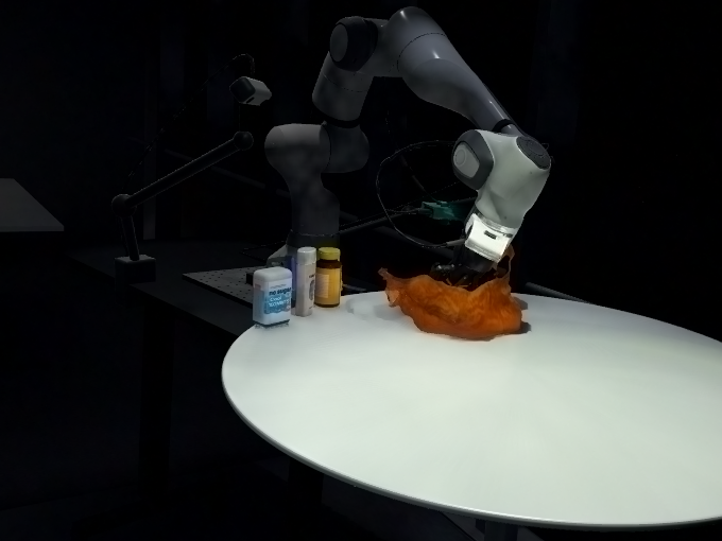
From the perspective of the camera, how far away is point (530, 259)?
8.099 feet

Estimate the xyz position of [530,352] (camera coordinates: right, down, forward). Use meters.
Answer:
(0.282, 0.137, 1.279)

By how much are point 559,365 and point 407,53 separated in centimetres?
62.7

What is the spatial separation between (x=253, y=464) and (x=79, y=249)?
4.169 ft

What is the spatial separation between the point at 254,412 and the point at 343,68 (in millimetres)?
795

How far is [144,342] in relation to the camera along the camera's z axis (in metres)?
2.382

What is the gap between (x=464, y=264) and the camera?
1.333 m

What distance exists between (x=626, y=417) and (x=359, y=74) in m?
0.938

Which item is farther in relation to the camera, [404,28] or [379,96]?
[379,96]

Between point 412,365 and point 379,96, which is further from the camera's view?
point 379,96

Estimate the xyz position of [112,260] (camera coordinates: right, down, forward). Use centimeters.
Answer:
(-64.9, -2.6, 212.0)

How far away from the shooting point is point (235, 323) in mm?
1690

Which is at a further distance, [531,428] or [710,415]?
[710,415]

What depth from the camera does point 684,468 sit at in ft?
2.950

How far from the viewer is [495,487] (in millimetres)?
840

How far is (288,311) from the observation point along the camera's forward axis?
1352 mm

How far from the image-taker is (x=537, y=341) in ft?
4.400

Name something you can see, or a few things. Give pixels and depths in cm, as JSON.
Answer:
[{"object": "mint container", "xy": [271, 285], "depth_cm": 131.0}, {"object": "shampoo bottle", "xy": [304, 298], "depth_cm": 139.7}, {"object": "orange plastic bag", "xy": [460, 306], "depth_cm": 130.0}]
